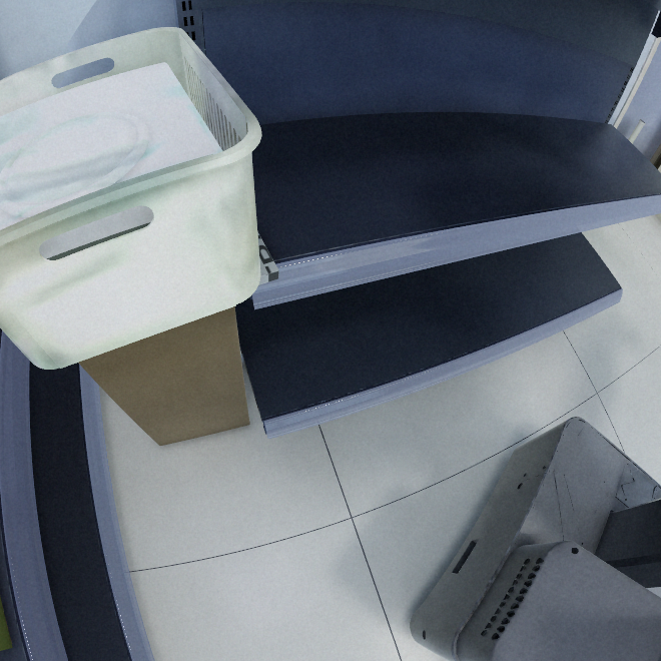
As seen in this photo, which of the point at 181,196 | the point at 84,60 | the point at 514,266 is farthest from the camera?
the point at 514,266

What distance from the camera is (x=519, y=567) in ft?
1.549

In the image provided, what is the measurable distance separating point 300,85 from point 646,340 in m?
1.388

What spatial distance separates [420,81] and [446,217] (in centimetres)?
33.3

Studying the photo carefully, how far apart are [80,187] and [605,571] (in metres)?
0.725

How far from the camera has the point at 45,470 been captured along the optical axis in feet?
1.921

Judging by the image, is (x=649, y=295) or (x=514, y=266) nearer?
(x=514, y=266)

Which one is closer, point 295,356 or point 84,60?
point 84,60

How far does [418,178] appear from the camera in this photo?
0.552m

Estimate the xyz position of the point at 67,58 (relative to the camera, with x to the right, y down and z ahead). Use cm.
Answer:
(-31.6, -34.1, 32.8)

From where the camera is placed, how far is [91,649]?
440 millimetres

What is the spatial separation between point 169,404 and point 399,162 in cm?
52.5

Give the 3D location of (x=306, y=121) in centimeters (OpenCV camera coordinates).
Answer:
(-3.1, -35.0, 59.9)

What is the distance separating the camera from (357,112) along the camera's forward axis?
25.71 inches

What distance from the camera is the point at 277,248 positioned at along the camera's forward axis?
0.446 m

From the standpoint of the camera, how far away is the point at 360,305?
0.878 meters

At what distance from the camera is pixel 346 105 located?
0.631 m
